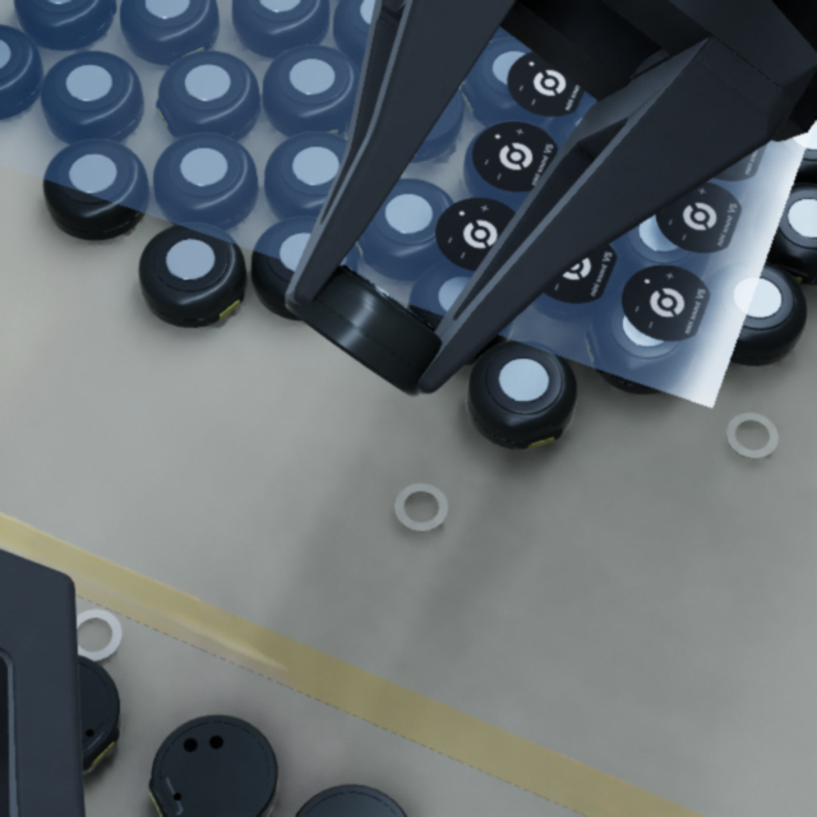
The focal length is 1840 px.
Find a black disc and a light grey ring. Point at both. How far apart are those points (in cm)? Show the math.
Black disc: pixel (506, 155), depth ≈ 51.8 cm
Light grey ring: pixel (442, 515), depth ≈ 47.9 cm
Gap across the image ≈ 10.1 cm
Depth gap = 51.8 - 47.9 = 3.9 cm
Distance = sqrt(gap across the image^2 + depth gap^2) = sqrt(10.1^2 + 3.9^2) = 10.8 cm
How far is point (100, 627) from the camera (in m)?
0.463
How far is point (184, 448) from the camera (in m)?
0.489
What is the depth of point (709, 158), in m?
0.313
